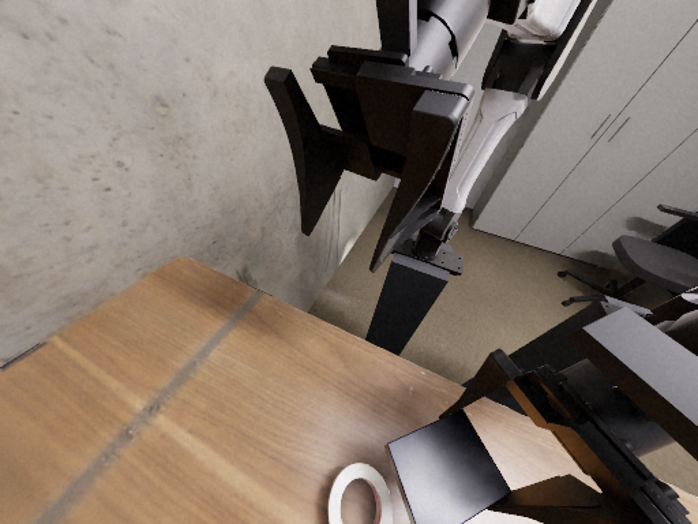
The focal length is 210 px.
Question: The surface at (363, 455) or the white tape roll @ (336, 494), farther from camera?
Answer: the surface at (363, 455)

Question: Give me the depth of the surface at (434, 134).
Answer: around 100 mm

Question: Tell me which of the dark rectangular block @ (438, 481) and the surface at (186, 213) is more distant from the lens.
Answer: the surface at (186, 213)

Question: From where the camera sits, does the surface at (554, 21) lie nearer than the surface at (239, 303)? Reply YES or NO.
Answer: YES

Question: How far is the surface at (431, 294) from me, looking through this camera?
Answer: around 542 mm

